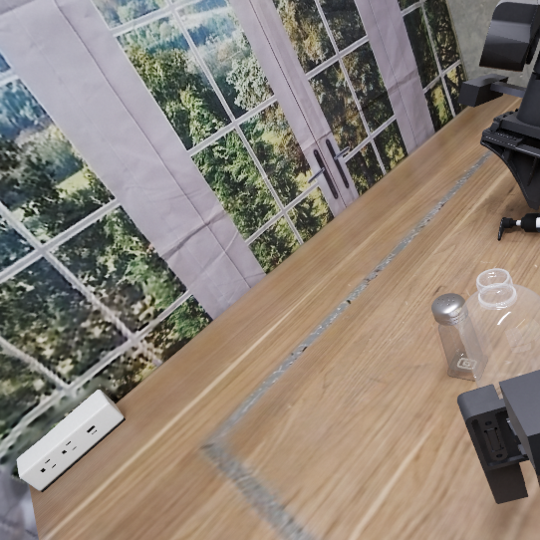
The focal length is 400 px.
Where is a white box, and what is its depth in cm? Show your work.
Position in the image: (69, 444)
Opposite edges: (55, 426), (82, 458)
Apparent span = sqrt((82 - 55)^2 + (458 - 426)^2) = 42 px
Actual span ≈ 6.8 cm
Distance = focal length * actual span / apparent span = 400 * 6.8 / 42 = 64.8 cm
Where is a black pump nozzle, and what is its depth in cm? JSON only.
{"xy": [535, 220], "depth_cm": 57.8}
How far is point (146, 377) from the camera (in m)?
0.722
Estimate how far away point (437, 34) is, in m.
1.148
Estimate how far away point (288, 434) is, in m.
0.480
